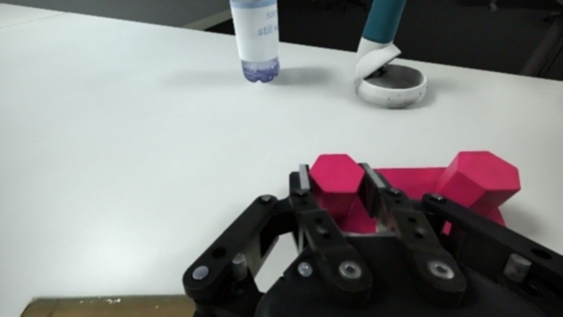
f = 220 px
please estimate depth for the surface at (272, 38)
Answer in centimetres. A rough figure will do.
31 cm from the camera.
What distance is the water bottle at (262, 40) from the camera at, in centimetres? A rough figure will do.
Estimated at 31 cm.
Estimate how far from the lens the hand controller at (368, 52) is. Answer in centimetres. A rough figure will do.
Depth: 29 cm.
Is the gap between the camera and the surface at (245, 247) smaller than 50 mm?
nope
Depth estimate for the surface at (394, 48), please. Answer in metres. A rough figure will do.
That's 0.28 m.
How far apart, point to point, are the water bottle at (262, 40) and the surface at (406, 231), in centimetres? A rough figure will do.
The distance is about 30 cm.
